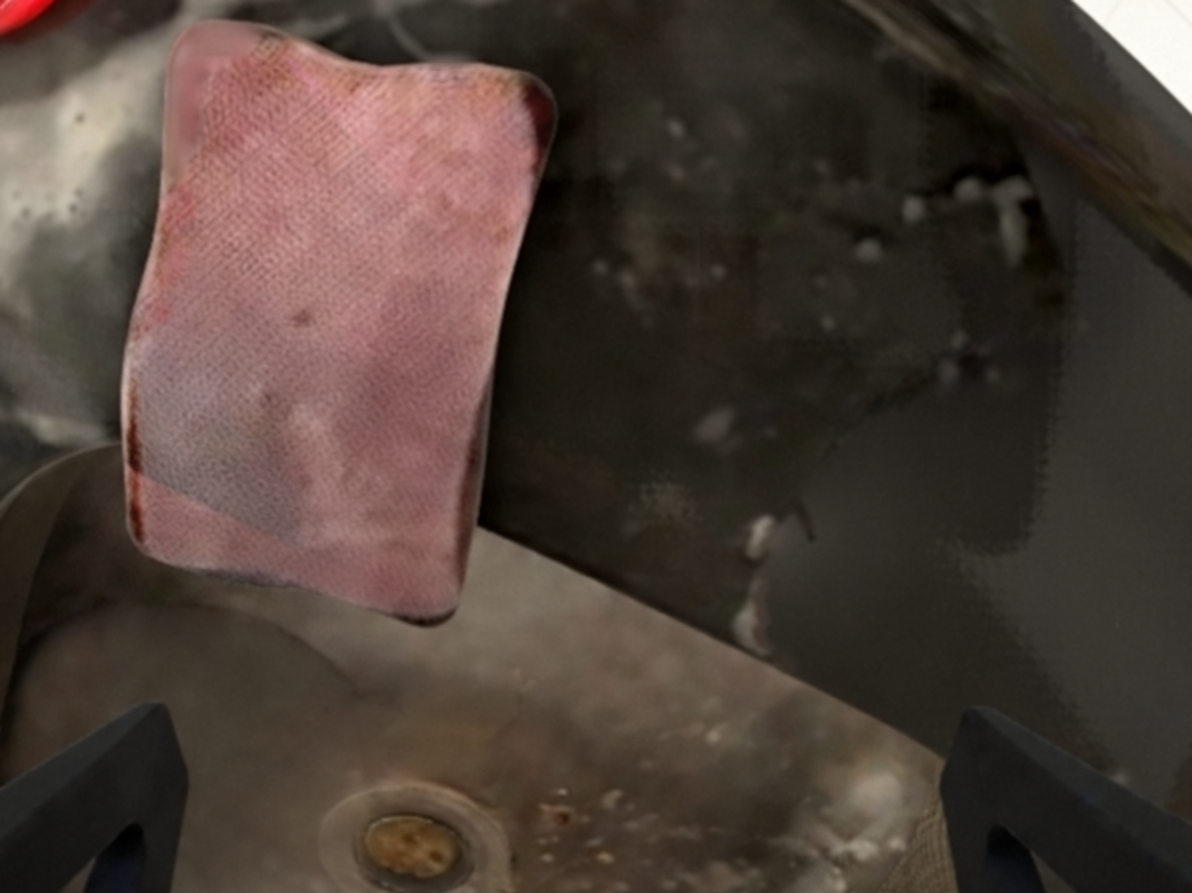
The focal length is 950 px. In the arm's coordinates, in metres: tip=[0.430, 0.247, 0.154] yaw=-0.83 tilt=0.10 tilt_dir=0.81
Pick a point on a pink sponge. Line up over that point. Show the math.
Pink sponge: pixel (384, 343)
Going straight down, the gripper lands at: (564, 464)
Error right in the picture ≈ -0.032 m
Error up in the picture ≈ 0.030 m
Picture right, in the arm's axes = (cos(yaw), sin(yaw)) = (cos(-0.83), sin(-0.83)) = (0.675, -0.738)
Picture up, in the arm's axes = (-sin(yaw), cos(yaw)) = (0.738, 0.675)
Move = error right × picture right + error up × picture up = -0.032 × (0.675, -0.738) + 0.030 × (0.738, 0.675) = (0.001, 0.044) m
Target = tip + move = (0.430, 0.247) + (0.001, 0.044) = (0.431, 0.291) m
Distance to move = √(0.001² + 0.044²) = 0.044 m
Lined up before moving (within 0.02 m)? 0.044 ≥ 0.02, so no
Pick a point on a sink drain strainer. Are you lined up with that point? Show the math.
Sink drain strainer: pixel (413, 852)
Going straight down, the gripper lands at: (564, 464)
Error right in the picture ≈ -0.061 m
Error up in the picture ≈ -0.225 m
Picture right, in the arm's axes = (cos(yaw), sin(yaw)) = (cos(-0.83), sin(-0.83)) = (0.675, -0.738)
Picture up, in the arm's axes = (-sin(yaw), cos(yaw)) = (0.738, 0.675)
Move = error right × picture right + error up × picture up = -0.061 × (0.675, -0.738) + (-0.225) × (0.738, 0.675) = (-0.207, -0.107) m
Target = tip + move = (0.430, 0.247) + (-0.207, -0.107) = (0.223, 0.140) m
Distance to move = √((-0.207)² + (-0.107)²) = 0.233 m
Lined up (within 0.02 m)? 0.233 ≥ 0.02, so no
